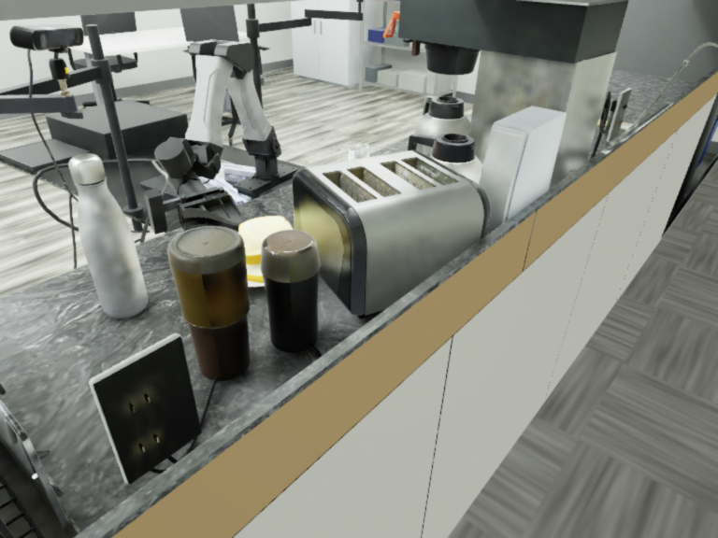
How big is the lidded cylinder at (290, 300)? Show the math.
Actual size ≈ 18.4 cm
Opposite edges: (290, 229), (290, 352)
Apparent size = 352 − 229 = 123 px
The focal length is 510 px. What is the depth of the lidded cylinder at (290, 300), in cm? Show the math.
Distance = focal length × actual size ÷ apparent size = 510 × 18.4 ÷ 123 = 76.3 cm
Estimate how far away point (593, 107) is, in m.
1.17
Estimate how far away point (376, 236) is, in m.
0.75
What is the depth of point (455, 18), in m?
1.15
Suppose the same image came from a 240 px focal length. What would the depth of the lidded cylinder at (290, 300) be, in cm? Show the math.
Distance = focal length × actual size ÷ apparent size = 240 × 18.4 ÷ 123 = 35.9 cm
